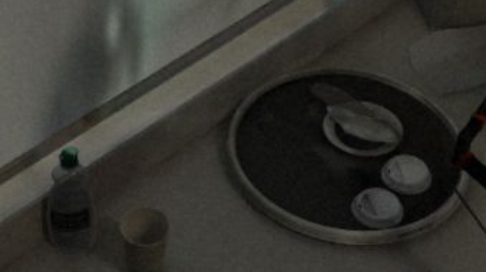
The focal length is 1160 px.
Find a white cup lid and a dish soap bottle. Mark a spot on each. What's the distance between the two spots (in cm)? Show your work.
White cup lid: pixel (410, 172), depth ~ 214.0 cm
Dish soap bottle: pixel (66, 204), depth ~ 197.8 cm
Gap across the image ~ 63.2 cm
Depth gap = 214.0 - 197.8 = 16.2 cm
Straight-line distance = sqrt(gap across the image**2 + depth gap**2) = sqrt(63.2**2 + 16.2**2) = 65.2 cm
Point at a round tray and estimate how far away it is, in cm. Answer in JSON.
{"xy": [267, 139], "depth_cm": 223.2}
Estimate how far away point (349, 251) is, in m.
2.059
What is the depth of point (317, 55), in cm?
244.0
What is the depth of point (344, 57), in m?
2.436
